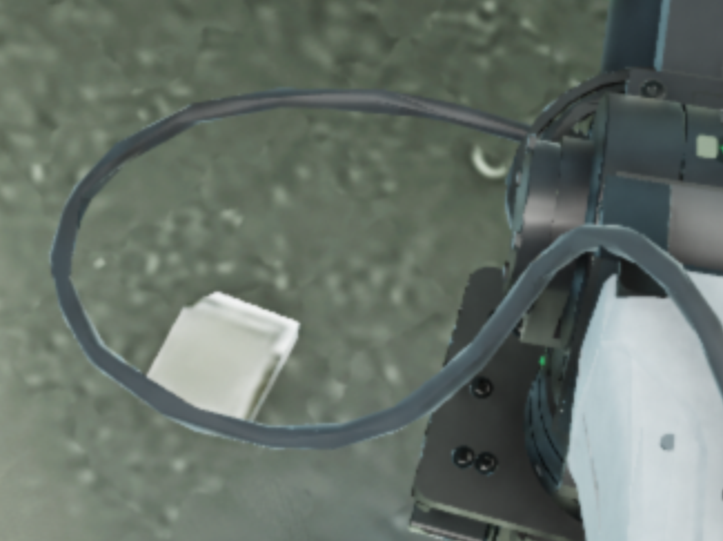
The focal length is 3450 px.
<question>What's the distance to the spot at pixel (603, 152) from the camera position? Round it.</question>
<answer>28in</answer>
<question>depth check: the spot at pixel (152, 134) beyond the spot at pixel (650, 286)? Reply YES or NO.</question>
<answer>YES</answer>
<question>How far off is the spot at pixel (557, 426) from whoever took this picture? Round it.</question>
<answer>29in</answer>
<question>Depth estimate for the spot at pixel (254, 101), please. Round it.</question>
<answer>36in</answer>
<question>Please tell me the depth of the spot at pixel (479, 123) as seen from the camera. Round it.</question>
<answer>36in</answer>
